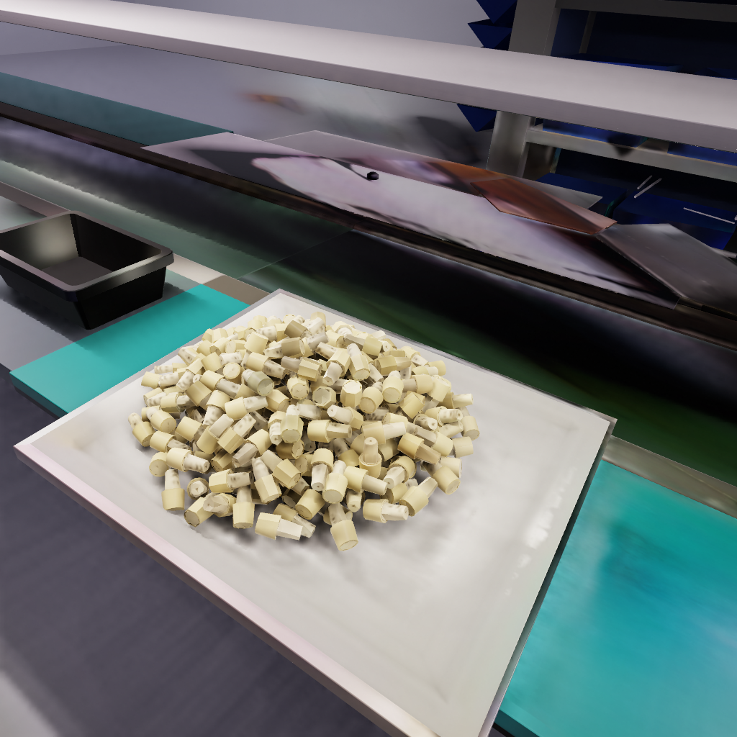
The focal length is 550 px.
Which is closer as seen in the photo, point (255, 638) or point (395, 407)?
point (395, 407)

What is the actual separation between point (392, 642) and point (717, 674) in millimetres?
258

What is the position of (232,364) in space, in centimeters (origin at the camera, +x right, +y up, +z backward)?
(-14.4, 0.4, -57.8)

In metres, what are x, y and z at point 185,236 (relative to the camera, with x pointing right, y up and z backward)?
(-0.368, 0.265, -1.099)

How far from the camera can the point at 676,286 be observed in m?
1.026

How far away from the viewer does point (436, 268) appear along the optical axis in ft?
3.454

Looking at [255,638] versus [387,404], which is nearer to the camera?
[387,404]

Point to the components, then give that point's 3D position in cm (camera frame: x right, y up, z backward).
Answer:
[279,429], at (-8.3, -5.7, -51.1)

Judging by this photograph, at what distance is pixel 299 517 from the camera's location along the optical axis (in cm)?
49.8

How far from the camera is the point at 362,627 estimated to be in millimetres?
442

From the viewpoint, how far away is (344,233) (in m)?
1.170

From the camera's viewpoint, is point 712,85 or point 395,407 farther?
point 712,85

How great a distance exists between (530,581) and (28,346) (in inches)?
27.10

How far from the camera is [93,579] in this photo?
123.8 cm

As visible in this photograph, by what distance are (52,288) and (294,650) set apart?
1.901 feet

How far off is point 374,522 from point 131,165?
1.335m

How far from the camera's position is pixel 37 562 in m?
1.266

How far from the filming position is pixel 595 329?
2.944 ft
